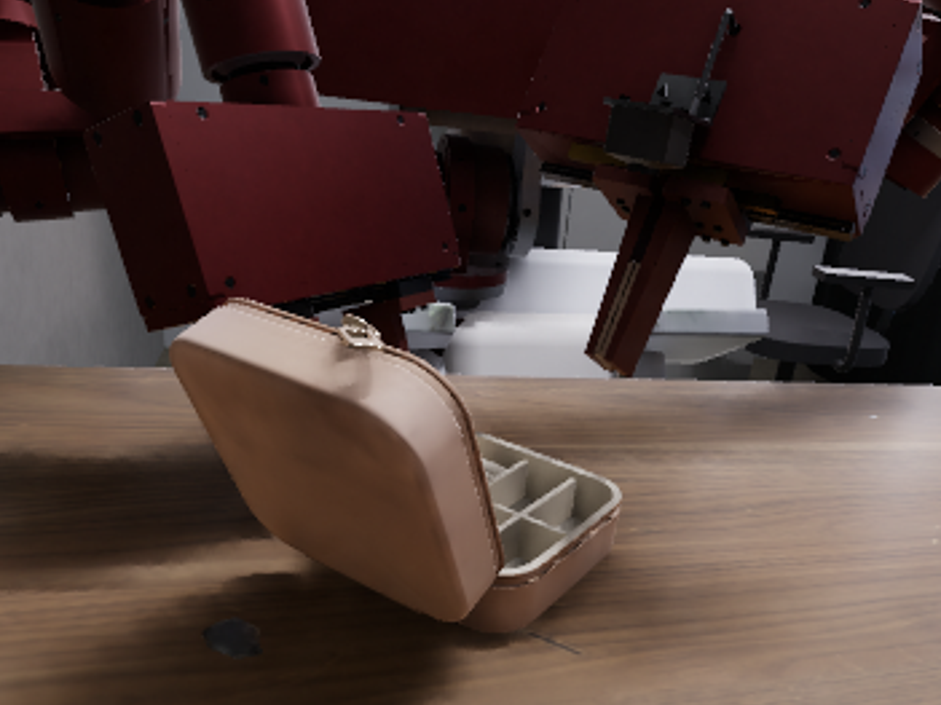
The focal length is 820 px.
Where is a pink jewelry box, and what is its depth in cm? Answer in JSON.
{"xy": [379, 424], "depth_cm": 20.9}
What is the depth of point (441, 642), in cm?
29.3
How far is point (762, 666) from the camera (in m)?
0.304
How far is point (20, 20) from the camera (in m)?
0.528
